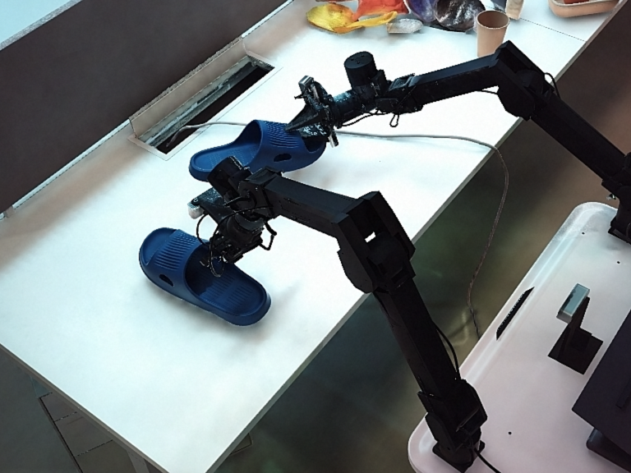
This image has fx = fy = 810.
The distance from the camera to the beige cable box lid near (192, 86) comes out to 1.88 m.
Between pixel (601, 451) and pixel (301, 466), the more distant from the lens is pixel (301, 466).
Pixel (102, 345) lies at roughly 1.44 m from the camera.
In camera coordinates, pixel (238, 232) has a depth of 1.35 m.
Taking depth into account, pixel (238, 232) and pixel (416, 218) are 0.42 m apart.
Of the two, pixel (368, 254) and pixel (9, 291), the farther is pixel (9, 291).
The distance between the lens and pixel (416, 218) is 1.61 m.
